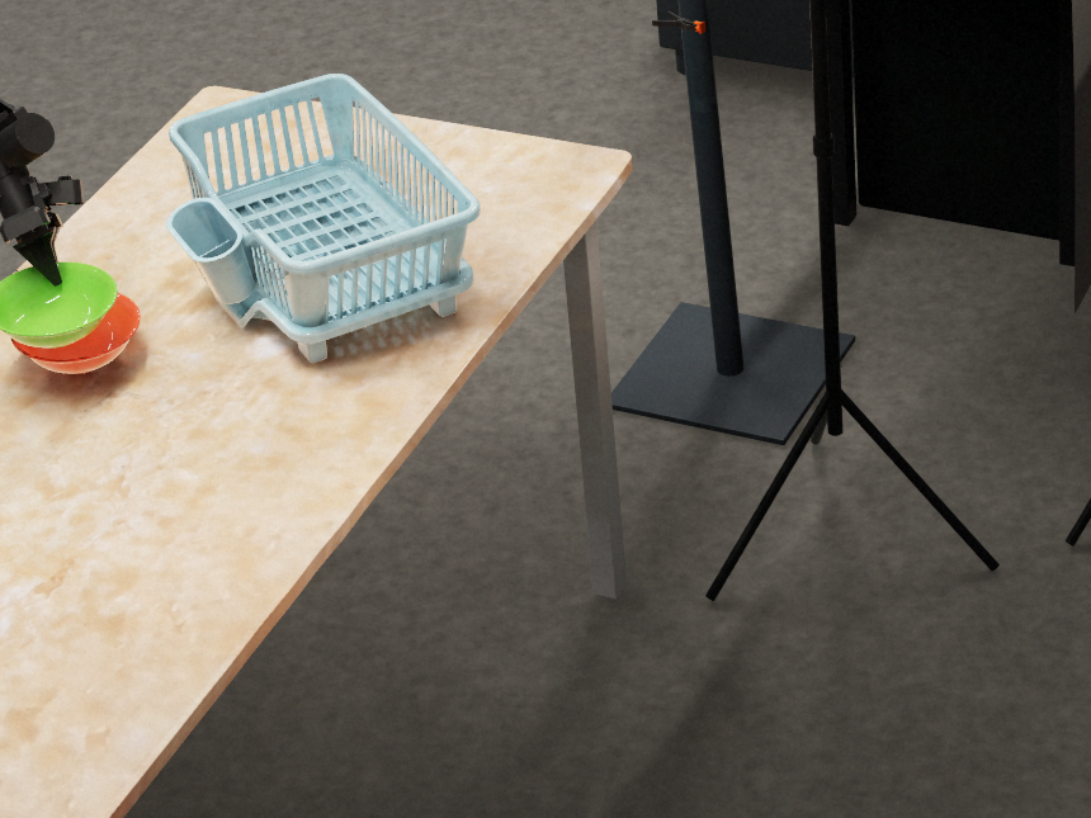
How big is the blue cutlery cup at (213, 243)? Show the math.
True size ≈ 15.6 cm
Endpoints: (185, 202), (249, 294)
Size in the image = √((249 − 185)² + (294 − 202)²) = 112 px
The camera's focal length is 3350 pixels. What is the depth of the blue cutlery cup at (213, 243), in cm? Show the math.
Distance from the camera = focal length × true size ÷ size in the image = 3350 × 15.6 ÷ 112 = 466.6 cm
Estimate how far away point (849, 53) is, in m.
5.771
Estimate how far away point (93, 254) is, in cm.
464.9
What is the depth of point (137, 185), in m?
4.799
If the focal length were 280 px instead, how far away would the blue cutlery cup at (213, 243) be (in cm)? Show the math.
Distance from the camera = focal length × true size ÷ size in the image = 280 × 15.6 ÷ 112 = 39.0 cm
